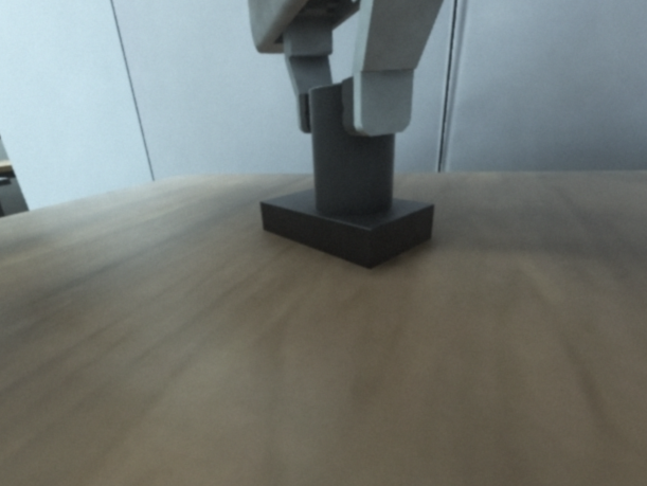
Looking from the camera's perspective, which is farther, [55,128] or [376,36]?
[55,128]

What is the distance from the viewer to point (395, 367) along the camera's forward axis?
7.5 centimetres

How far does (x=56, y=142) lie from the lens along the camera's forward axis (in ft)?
1.684

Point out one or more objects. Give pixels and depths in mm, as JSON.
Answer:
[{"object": "dark grey peg", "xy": [376, 226], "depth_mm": 121}]

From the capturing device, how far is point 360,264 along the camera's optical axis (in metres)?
0.127

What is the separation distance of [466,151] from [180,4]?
0.355 meters

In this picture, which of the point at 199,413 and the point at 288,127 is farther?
the point at 288,127

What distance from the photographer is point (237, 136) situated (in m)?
0.387

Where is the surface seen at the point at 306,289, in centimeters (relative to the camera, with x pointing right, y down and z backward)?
(-0.7, 1.7, -11.2)

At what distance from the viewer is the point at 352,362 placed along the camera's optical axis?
0.077 metres

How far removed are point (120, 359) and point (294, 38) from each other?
0.491ft

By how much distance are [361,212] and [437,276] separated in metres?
0.040

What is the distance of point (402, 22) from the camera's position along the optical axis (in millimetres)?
88

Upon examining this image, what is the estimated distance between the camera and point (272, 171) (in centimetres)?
38.6

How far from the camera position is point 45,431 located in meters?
0.059

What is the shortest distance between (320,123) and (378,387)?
100mm

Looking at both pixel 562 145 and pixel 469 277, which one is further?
pixel 562 145

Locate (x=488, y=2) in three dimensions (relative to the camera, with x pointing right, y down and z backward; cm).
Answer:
(12.9, -19.0, -27.0)
